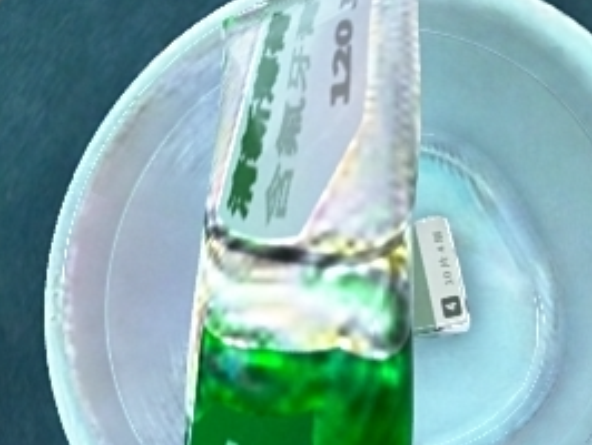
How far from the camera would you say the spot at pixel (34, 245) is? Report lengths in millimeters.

370 millimeters

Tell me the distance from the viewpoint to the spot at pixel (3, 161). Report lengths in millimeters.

421 millimeters

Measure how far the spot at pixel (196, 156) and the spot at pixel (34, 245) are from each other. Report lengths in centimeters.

18.2 centimeters

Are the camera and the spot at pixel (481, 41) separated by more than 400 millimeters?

No

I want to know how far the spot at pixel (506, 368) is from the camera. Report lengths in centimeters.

22.4 centimeters

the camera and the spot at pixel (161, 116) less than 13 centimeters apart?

No

